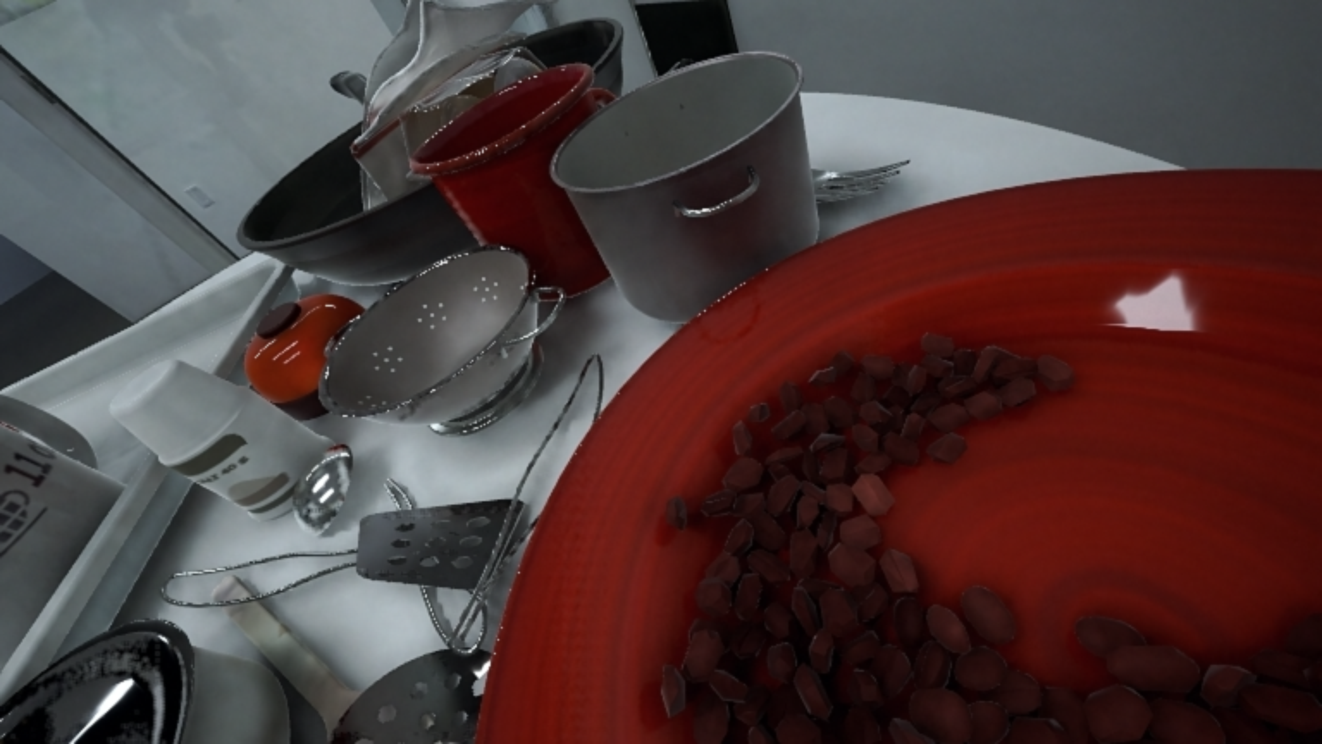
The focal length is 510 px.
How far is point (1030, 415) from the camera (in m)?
0.133
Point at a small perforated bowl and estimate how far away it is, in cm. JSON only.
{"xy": [434, 350], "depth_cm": 24.3}
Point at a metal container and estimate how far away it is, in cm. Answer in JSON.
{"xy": [694, 155], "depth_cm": 23.9}
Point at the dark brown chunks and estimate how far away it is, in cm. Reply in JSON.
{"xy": [978, 724], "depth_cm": 9.2}
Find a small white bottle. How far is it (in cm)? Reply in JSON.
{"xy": [245, 436], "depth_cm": 20.2}
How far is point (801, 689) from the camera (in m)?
0.103
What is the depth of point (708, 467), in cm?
14.7
